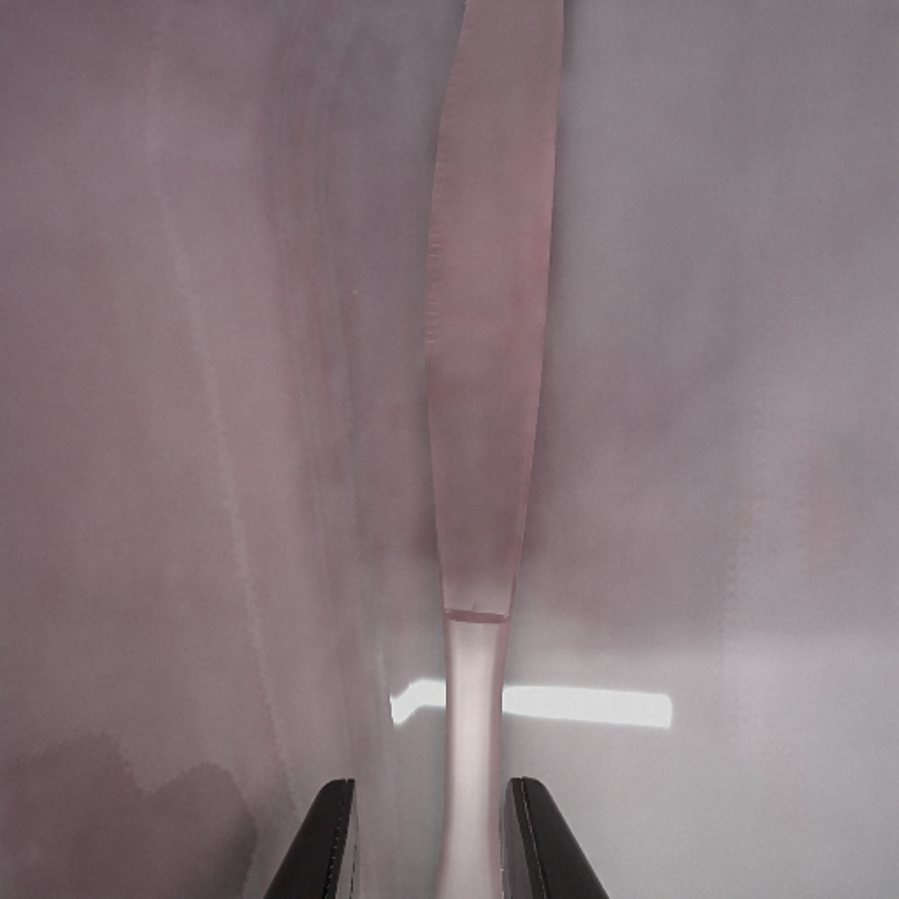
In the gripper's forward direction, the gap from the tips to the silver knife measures 0.030m.
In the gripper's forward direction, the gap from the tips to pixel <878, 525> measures 0.024m.
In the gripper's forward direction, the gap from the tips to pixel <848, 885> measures 0.013m.
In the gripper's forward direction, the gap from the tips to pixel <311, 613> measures 0.022m.
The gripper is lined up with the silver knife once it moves 0.009m to the right and 0.043m up.
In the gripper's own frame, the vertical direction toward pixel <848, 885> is down.
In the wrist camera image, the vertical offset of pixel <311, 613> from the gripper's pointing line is 0.017m up.
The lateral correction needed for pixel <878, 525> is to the right.
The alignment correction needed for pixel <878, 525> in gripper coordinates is 0.064m to the right and 0.030m up.
